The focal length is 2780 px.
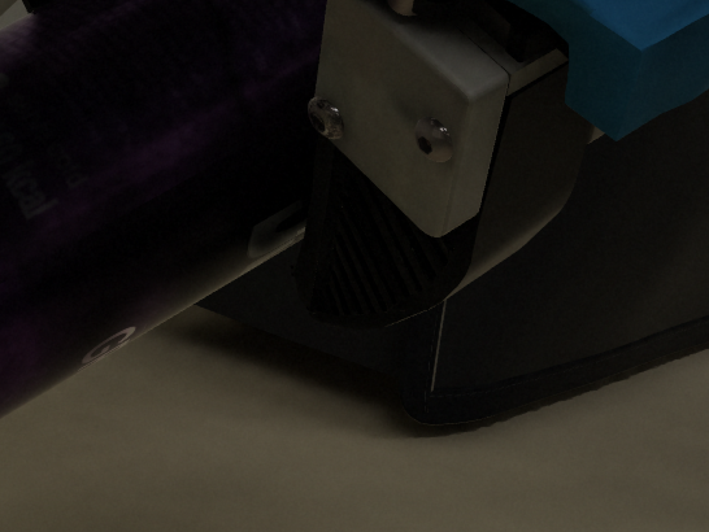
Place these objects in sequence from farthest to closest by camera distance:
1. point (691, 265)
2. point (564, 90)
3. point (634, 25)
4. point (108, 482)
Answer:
point (691, 265)
point (108, 482)
point (564, 90)
point (634, 25)

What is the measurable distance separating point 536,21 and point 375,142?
0.04m

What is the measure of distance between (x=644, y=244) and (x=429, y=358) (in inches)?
3.77

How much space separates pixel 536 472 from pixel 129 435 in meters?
0.12

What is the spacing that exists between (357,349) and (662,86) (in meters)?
0.45

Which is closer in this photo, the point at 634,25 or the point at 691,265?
the point at 634,25

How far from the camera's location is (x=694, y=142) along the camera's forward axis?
87.5 centimetres

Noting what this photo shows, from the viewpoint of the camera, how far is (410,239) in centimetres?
44.4

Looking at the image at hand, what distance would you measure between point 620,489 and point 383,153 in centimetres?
40.1

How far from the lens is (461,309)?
2.693ft

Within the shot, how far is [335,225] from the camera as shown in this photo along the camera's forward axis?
1.511 ft

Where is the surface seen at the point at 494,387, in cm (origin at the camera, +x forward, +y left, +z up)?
(83.9, -4.2, -3.7)

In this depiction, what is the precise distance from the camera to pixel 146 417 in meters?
0.81

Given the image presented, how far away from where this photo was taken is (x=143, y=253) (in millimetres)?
450

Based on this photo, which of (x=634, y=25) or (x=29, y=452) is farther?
(x=29, y=452)

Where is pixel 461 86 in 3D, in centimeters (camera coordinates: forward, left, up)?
(39.5, -1.5, 2.6)

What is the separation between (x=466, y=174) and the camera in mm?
410

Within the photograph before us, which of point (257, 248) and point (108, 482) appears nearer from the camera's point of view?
point (257, 248)

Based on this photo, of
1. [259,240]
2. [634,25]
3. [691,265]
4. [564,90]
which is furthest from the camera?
[691,265]

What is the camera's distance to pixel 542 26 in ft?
1.30

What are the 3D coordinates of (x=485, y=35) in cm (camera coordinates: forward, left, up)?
(40.2, -1.9, 3.3)

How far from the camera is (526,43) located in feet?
1.30

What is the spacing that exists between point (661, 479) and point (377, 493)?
97 mm
